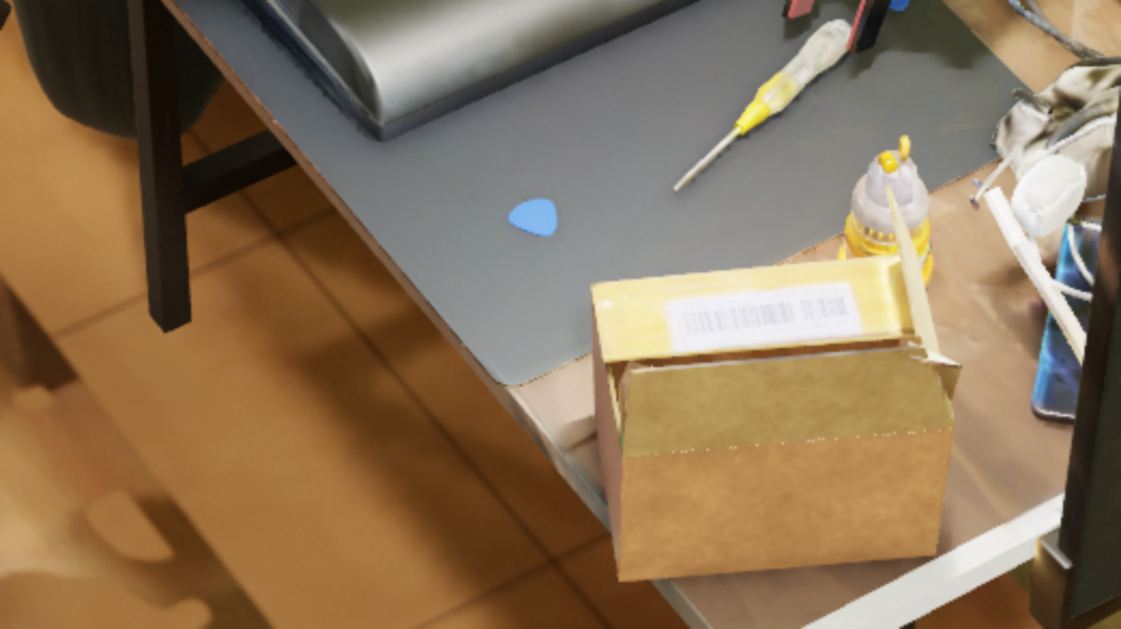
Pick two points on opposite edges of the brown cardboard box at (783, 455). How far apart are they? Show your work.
True size: about 16.8 cm
Endpoints: (767, 266), (793, 566)
Size in pixels = sqrt((793 - 767)^2 + (566 - 266)^2) = 301 px
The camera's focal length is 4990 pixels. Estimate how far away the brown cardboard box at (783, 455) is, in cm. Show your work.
Depth = focal length * true size / size in pixels = 4990 * 16.8 / 301 = 278.5 cm
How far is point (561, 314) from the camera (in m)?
2.90
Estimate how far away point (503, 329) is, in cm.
289.2
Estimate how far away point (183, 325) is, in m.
3.84
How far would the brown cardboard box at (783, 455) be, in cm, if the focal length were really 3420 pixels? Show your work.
Depth = focal length * true size / size in pixels = 3420 * 16.8 / 301 = 190.9 cm
